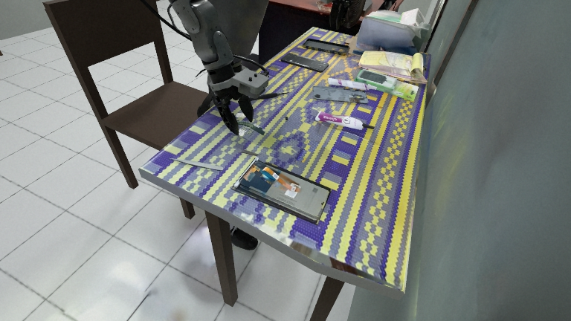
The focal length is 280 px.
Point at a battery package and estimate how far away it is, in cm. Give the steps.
Pixel: (405, 91)
Edge pixels: (357, 74), (416, 93)
Size in the image = √((416 - 357)² + (93 - 74)²) = 62 px
Real size ≈ 19.1 cm
Depth = focal length × real size / size in the image = 280 × 19.1 / 62 = 86.3 cm
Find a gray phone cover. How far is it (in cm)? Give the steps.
Pixel: (348, 95)
Edge pixels: (312, 92), (367, 97)
Size in the image = √((367 - 312)² + (97 - 92)²) = 55 px
Real size ≈ 16.3 cm
Depth = focal length × real size / size in the image = 280 × 16.3 / 55 = 83.0 cm
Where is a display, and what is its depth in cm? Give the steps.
Pixel: (262, 175)
Edge pixels: (248, 172), (324, 205)
Size in the image = √((324 - 248)² + (205 - 172)²) = 83 px
Real size ≈ 16.4 cm
Depth = focal length × real size / size in the image = 280 × 16.4 / 83 = 55.3 cm
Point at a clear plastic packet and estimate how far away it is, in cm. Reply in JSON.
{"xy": [253, 134], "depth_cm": 61.1}
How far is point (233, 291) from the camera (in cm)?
102.4
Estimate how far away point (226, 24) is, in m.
0.726
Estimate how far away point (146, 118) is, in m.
1.203
